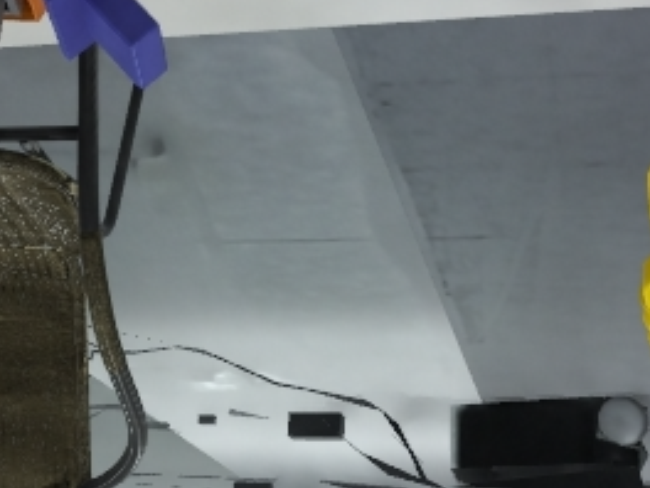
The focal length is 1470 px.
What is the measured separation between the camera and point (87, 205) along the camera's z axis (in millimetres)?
1656

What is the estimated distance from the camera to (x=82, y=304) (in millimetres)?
1964

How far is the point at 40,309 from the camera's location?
1987 mm

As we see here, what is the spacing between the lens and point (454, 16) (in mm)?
643

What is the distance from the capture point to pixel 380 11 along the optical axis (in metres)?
0.641

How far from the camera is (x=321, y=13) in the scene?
645 millimetres

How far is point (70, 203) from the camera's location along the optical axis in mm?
1743
